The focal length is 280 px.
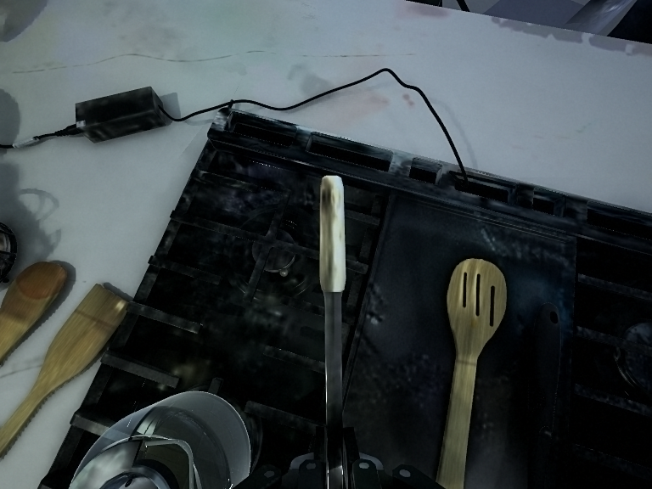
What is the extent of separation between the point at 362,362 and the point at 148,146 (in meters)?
0.428

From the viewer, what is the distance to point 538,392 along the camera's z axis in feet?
0.891

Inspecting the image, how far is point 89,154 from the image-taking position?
1.347 feet

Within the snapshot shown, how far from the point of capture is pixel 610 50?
1.526 ft

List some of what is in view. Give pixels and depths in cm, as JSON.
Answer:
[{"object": "wooden utensil", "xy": [42, 289], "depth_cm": 34.2}, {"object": "black power adapter", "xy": [118, 120], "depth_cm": 39.1}, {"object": "black stovetop", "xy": [80, 422], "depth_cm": 27.9}, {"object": "dark grey utensil", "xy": [537, 420], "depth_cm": 26.4}]

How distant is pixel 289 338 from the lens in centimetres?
35.2

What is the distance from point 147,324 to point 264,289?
14.6cm

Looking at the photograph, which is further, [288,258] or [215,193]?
[215,193]

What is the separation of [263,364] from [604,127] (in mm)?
604

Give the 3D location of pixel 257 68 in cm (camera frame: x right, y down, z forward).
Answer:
(-11.4, -29.3, 45.8)

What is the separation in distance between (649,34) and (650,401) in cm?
86.3

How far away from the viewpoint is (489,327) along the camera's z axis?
0.301 metres

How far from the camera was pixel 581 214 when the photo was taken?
34.3cm

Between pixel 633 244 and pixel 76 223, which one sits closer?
pixel 633 244

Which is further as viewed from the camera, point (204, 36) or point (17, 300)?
point (204, 36)

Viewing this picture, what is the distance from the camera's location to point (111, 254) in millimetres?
365

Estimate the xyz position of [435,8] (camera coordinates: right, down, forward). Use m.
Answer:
(0.197, -0.425, 0.497)

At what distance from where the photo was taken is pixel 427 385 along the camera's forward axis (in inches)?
11.56
